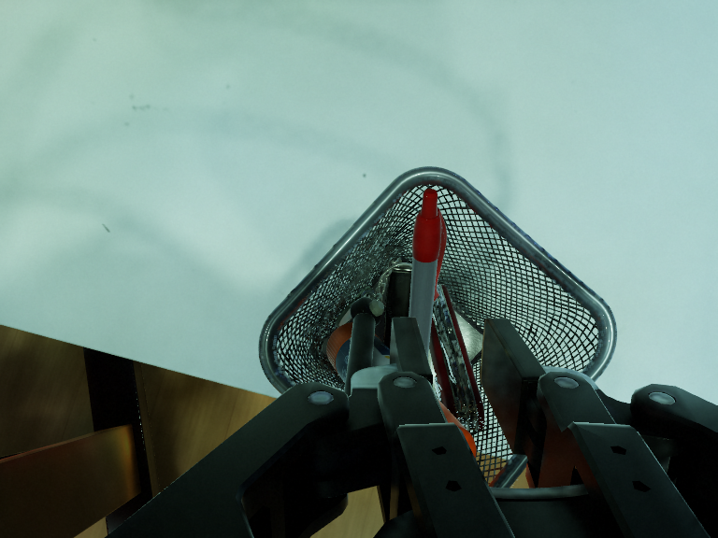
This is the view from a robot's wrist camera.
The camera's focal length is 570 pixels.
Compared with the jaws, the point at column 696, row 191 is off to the right.
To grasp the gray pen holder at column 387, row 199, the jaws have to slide left.
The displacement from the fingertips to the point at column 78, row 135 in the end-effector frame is 17.9 centimeters left, 5.0 centimeters up and 17.0 centimeters forward.
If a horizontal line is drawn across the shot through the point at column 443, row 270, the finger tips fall below it.
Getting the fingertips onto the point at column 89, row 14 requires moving 17.7 centimeters left, 11.6 centimeters up and 20.3 centimeters forward.
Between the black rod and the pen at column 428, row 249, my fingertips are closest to the pen.
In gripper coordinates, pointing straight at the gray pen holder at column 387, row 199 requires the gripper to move up.
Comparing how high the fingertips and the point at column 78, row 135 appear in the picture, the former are lower.
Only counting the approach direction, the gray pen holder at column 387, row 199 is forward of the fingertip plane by 4.3 centimeters.
